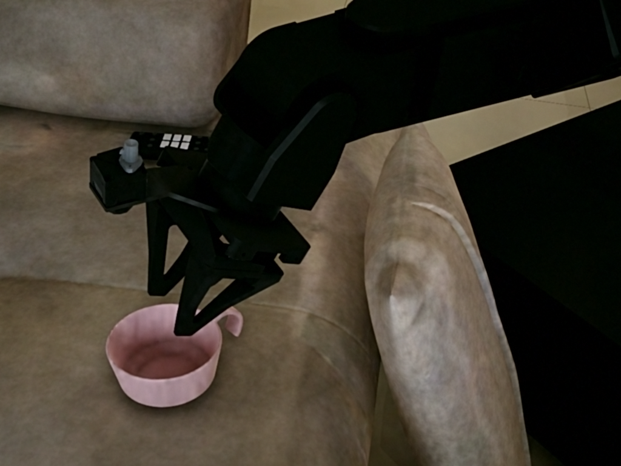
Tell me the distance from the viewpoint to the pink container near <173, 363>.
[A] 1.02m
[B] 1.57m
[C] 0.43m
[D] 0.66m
D
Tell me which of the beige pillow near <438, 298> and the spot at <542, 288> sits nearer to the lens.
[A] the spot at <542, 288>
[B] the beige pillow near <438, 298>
B
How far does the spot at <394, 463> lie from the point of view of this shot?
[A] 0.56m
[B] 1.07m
B
